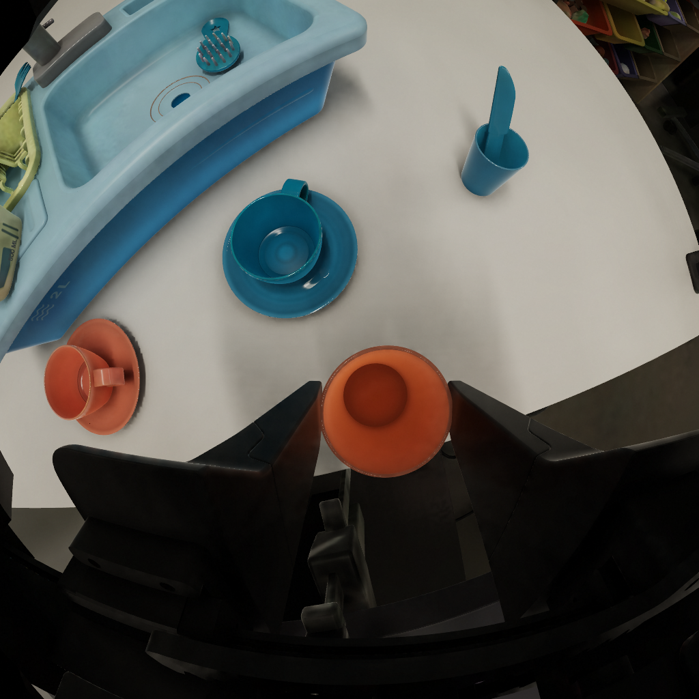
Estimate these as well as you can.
Which one is closer up, the blue container seen at <276, 223> or the orange cup seen at <375, 411>? Answer in a sentence.

The orange cup is in front.

Which one is closer up, the orange container seen at <67, 389> or the blue knife seen at <501, 105>? Answer in a sentence.

The blue knife is in front.

I need the actual distance from the blue container seen at <276, 223> to the orange cup seen at <375, 411>, not the on-screen one. In cm, please. Answer in a sentence.

That's roughly 16 cm.

Which is at a greater distance from the camera, the blue utensil seen at <220, 52> or the point at <43, 192>? Answer in a sentence.

The farther one is the blue utensil seen at <220, 52>.

Can you measure the orange container seen at <67, 389> to the blue utensil seen at <220, 52>? In cm, please. Tell me briefly.

Roughly 31 cm in a straight line.

What distance is the point at <283, 220> from the camera at? In cm, please. Tell me briefly.

About 23 cm.

Could you work out the distance between the point at <43, 192> and the point at <283, 220>? In cm, please. Tell me briefly.

Looks like 18 cm.

What's the depth of the blue cup seen at <483, 180> in this frame? In cm, please. Tell me briefly.

Around 21 cm.

